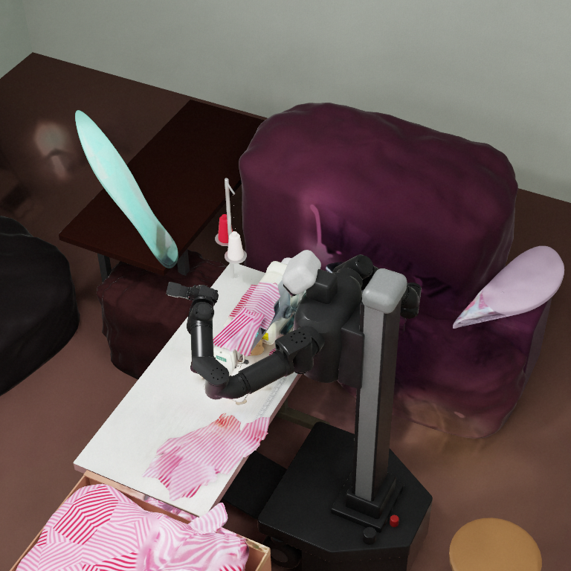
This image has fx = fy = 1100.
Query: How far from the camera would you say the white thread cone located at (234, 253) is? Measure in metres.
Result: 4.54
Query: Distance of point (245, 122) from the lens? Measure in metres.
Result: 5.60
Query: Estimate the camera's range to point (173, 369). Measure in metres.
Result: 4.37
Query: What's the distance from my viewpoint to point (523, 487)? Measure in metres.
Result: 4.83
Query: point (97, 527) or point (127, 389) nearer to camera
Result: point (97, 527)
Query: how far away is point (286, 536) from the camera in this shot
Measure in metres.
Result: 4.35
